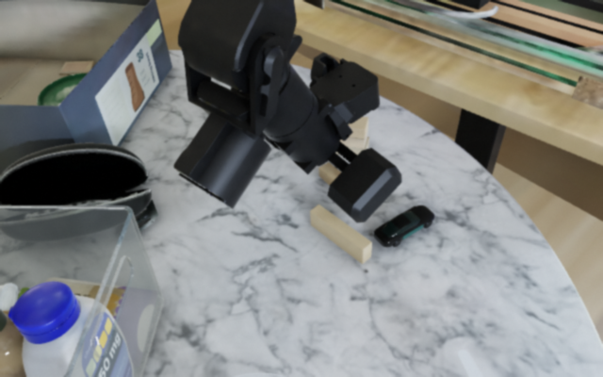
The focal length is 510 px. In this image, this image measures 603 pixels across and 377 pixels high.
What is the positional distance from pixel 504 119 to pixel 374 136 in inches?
6.18

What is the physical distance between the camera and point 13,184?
22.67 inches

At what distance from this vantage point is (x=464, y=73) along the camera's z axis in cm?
64.3

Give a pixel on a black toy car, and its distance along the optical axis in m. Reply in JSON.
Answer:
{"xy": [392, 236], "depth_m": 0.526}

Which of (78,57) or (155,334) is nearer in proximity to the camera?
(155,334)

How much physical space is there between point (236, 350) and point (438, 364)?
0.589 ft

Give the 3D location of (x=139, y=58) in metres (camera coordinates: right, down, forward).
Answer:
(-0.220, -0.177, 0.697)

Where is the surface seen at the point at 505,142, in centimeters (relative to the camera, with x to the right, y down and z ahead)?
(67.8, -15.2, 169.8)

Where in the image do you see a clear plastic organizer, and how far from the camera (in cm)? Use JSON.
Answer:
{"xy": [73, 233], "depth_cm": 44.5}

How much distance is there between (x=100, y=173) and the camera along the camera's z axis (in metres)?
0.601

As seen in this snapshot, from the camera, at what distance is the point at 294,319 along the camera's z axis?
481 millimetres

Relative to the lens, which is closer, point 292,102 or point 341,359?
point 292,102

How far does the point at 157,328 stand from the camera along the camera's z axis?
482 mm

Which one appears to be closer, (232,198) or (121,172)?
(232,198)

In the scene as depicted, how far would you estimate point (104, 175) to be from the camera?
602 millimetres

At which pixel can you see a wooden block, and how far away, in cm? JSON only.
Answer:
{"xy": [330, 231], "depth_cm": 53.3}

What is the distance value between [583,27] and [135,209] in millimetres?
582

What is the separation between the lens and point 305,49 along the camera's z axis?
2169mm

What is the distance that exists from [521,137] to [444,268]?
53.67 inches

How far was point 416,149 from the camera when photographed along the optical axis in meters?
0.639
